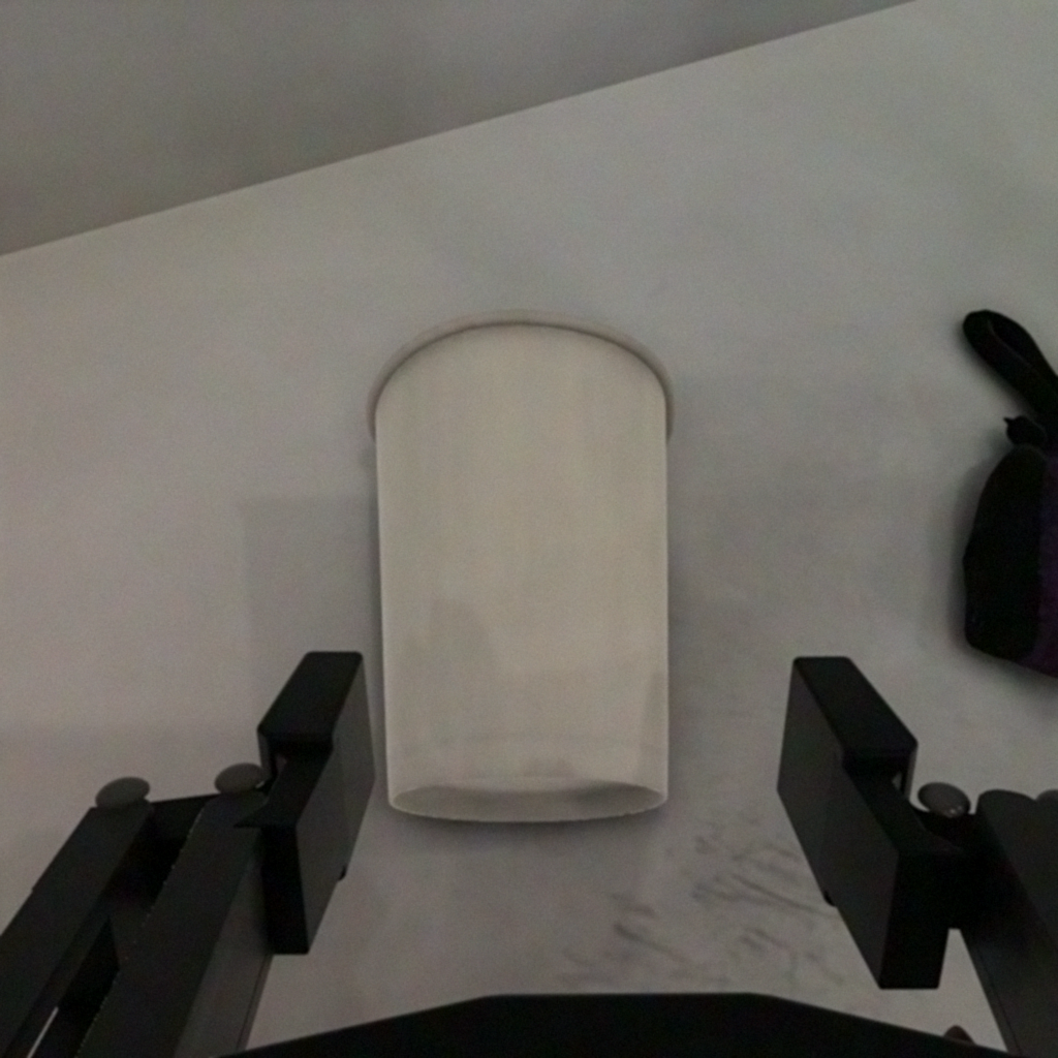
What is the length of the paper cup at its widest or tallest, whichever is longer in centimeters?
10.4
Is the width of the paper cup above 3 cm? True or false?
True
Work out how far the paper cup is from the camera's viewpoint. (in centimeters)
13.7
